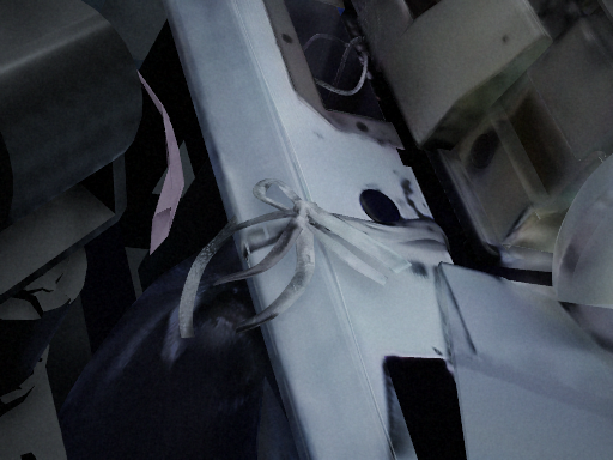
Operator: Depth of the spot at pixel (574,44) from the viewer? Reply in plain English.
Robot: The camera is 0.653 meters from the spot at pixel (574,44).
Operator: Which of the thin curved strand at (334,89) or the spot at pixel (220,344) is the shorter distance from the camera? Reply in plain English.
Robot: The spot at pixel (220,344) is in front.
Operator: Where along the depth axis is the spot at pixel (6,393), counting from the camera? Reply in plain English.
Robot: 0.416 meters, roughly.
